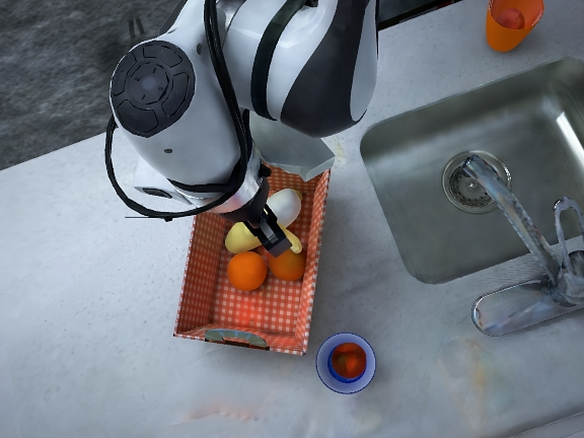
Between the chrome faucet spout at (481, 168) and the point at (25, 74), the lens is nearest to the chrome faucet spout at (481, 168).
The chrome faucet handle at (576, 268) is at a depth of 67 centimetres.
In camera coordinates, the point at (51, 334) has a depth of 84 centimetres.
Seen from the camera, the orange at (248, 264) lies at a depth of 78 centimetres.
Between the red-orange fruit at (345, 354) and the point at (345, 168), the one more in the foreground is the red-orange fruit at (345, 354).
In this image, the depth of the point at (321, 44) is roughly 41 centimetres.
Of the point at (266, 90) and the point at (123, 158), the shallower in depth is the point at (266, 90).
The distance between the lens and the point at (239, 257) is 79 centimetres.
